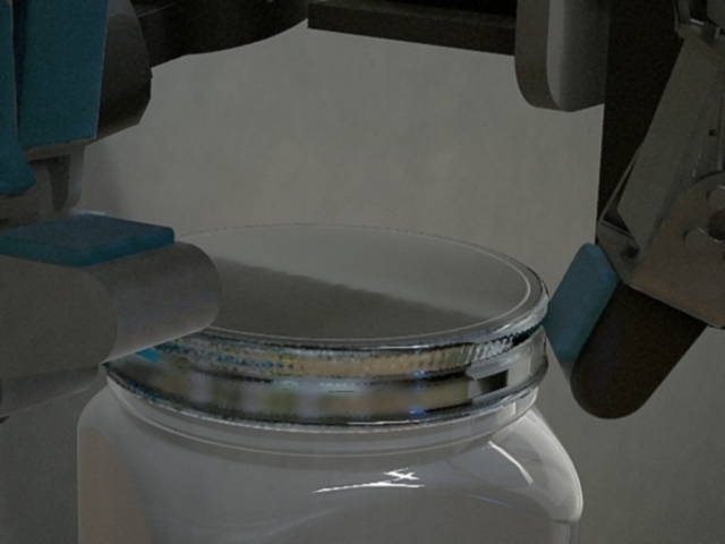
Question: Relative to the camera, is pixel [573, 56] farther off than pixel [684, 283]?
Answer: Yes

Question: whats closer to the camera pixel [33, 453] or pixel [380, 331]
Answer: Pixel [380, 331]

Question: How far away from the viewer does pixel [653, 483] sit in mm?
Answer: 1973 mm

Question: Pixel [598, 307] is how far from the camera in mm?
Answer: 312 mm

Question: Distance of pixel [17, 436] from the lens in mm?
Answer: 1170 mm

Question: How far is it from pixel [33, 453] over to pixel [684, 283] in mm?
Answer: 931 mm

Question: How far apart are pixel [380, 331] and pixel [17, 436] in real space, point to point in mm?
Answer: 901 mm

